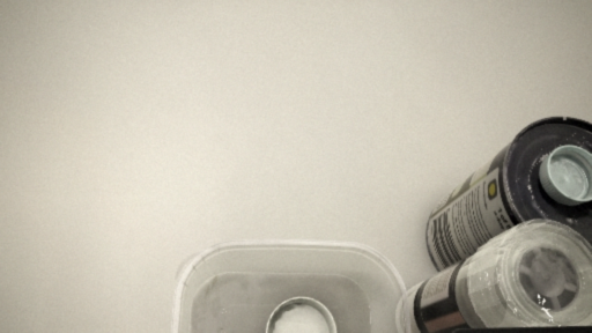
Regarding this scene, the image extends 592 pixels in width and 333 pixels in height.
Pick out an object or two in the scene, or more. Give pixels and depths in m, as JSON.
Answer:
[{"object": "small white cap", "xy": [556, 169], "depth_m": 0.268}]

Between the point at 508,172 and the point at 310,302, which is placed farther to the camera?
the point at 310,302

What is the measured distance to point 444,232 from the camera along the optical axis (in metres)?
0.33

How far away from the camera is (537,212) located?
0.26m

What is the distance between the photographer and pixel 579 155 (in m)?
0.27

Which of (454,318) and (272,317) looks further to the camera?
(272,317)

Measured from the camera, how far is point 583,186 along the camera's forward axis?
0.875 ft

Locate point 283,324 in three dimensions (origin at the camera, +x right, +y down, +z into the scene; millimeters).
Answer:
(-7, 91, 323)

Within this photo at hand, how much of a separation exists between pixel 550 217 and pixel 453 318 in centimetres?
6.6

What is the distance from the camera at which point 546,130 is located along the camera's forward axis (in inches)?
11.12

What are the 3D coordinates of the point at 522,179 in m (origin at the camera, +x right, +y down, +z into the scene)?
(0.108, 0.006, 0.269)

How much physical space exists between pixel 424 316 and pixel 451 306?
1.32 inches

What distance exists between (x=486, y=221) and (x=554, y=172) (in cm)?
4.0

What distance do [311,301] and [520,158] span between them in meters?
0.14

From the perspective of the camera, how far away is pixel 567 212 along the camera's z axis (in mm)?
267

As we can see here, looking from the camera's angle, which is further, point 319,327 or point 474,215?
point 319,327

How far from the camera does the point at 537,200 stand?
267mm

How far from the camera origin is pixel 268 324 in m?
0.31
